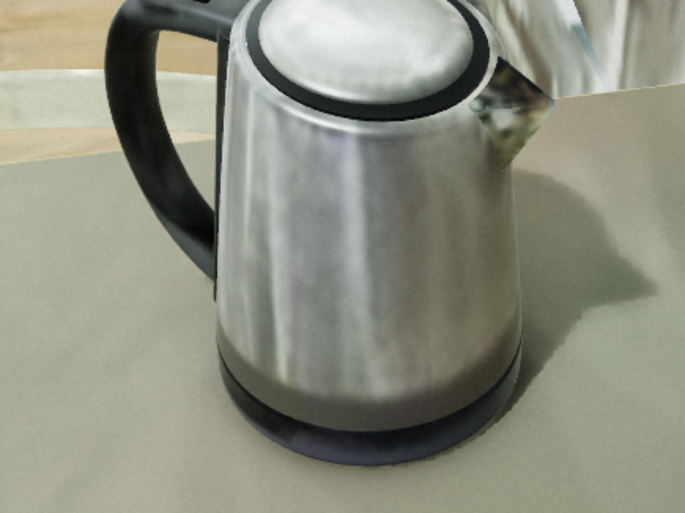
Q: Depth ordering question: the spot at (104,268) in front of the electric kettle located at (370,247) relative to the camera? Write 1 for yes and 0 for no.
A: 0
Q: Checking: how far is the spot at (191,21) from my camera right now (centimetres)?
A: 65.4
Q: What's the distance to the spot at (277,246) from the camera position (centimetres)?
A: 64.8
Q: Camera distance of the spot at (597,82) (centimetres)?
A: 140.0
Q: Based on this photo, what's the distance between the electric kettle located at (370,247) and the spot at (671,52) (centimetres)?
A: 63.5
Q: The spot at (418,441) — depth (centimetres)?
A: 69.8
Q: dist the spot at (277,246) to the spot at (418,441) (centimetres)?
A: 11.4
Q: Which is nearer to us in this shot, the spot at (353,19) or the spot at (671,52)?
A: spot at (353,19)
